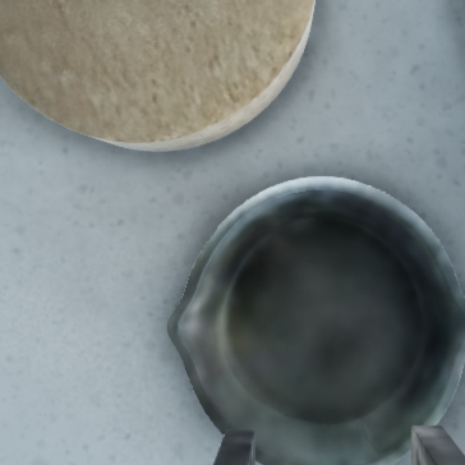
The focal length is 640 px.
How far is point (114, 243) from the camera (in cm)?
23.3
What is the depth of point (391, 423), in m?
0.215
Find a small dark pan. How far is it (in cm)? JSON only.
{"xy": [343, 381], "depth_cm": 22.8}
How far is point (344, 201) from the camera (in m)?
0.215
